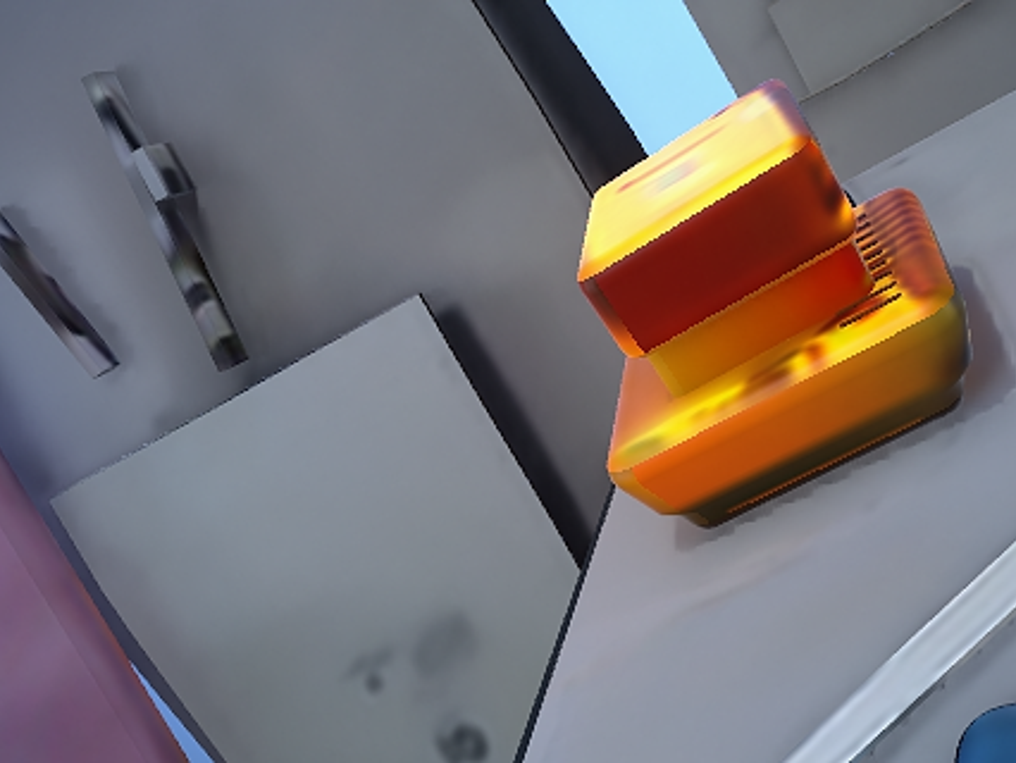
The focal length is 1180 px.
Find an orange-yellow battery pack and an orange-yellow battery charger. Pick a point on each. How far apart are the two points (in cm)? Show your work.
Orange-yellow battery pack: at (707, 273), depth ≈ 35.9 cm
Orange-yellow battery charger: at (914, 318), depth ≈ 34.0 cm
Gap across the image ≈ 6.0 cm
Depth gap = 35.9 − 34.0 = 1.9 cm
Distance = √(gap across the image² + depth gap²) = √(6.0² + 1.9²) = 6.3 cm
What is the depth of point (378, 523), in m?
1.742
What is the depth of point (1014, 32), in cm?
119.2
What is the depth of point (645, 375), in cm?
42.2
